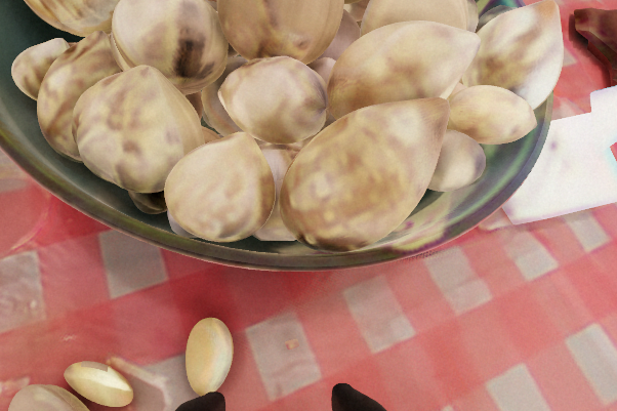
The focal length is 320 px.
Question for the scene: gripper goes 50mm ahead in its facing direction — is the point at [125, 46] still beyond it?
no
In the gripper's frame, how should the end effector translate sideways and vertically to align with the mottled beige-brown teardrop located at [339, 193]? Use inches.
right by 0.7 / up by 2.2
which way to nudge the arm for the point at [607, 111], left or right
right
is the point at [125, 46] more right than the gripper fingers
no
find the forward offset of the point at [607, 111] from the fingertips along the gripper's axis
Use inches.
5.0
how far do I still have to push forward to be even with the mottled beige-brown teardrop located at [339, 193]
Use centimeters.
0.6
